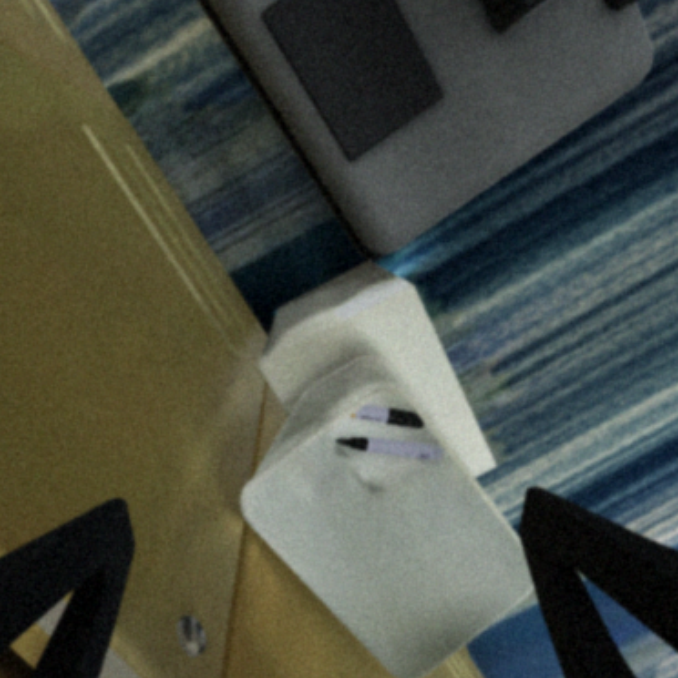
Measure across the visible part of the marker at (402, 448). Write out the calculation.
Real span ≈ 12.1 cm
Edges: (335, 441), (442, 453)
Apparent span = √((442 − 335)² + (453 − 441)²) = 108 px
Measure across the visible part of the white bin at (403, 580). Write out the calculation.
Real span ≈ 24.7 cm
Edges: (293, 410), (473, 639)
Apparent span = √((473 − 293)² + (639 − 410)²) = 291 px
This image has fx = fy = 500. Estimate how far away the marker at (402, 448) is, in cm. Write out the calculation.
Distance = focal length × real span / apparent span = 500 × 12.1 / 108 = 56.0 cm
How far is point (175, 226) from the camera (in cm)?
69.3
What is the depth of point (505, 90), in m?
0.666
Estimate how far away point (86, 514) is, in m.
0.098
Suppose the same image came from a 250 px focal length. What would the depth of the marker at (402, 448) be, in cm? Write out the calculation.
Distance = focal length × real span / apparent span = 250 × 12.1 / 108 = 28.0 cm
